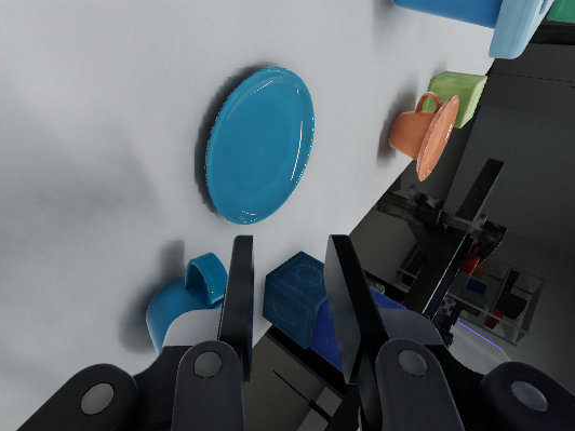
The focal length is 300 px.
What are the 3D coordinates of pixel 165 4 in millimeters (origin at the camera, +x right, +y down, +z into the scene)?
(-48, -83, 114)

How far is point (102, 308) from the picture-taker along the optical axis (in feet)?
0.47

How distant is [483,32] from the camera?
0.53m

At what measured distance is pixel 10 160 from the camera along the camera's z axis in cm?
9.4

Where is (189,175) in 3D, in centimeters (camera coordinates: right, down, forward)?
(-5.2, -2.1, 15.6)

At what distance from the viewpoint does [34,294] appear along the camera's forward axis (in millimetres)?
116

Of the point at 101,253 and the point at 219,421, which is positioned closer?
the point at 219,421

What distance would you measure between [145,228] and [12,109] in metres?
0.07

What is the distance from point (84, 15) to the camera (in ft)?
0.31

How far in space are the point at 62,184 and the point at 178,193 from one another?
0.05 metres

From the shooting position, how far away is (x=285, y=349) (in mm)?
1096

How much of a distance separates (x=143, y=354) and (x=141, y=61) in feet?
0.55

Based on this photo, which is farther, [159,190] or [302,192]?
[302,192]

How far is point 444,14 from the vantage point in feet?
0.74

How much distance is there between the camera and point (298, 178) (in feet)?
0.75

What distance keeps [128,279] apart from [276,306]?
150 millimetres

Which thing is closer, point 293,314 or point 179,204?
point 179,204
